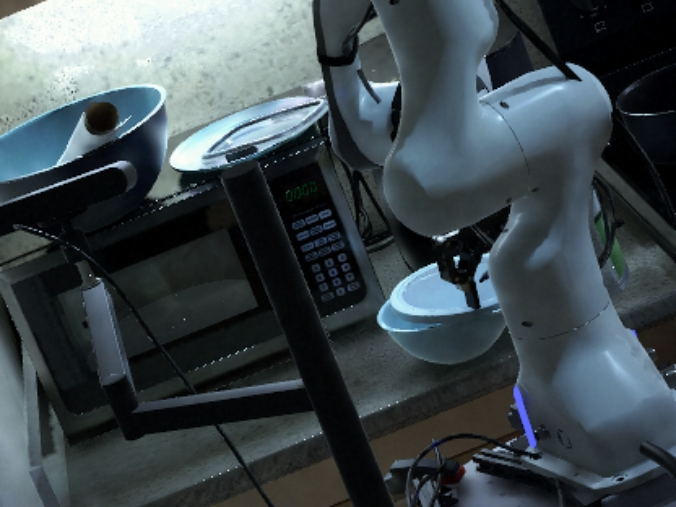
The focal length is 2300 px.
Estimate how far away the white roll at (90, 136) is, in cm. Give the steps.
Actual span: about 4.1 cm
Opposite edges: (76, 126), (102, 145)
Apparent span = sqrt((102 - 76)^2 + (145 - 126)^2) = 32 px
Depth = focal length * actual span / apparent span = 2300 * 4.1 / 32 = 294.7 cm
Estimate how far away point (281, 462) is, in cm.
291.1
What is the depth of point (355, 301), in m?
3.125
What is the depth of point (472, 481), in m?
2.521
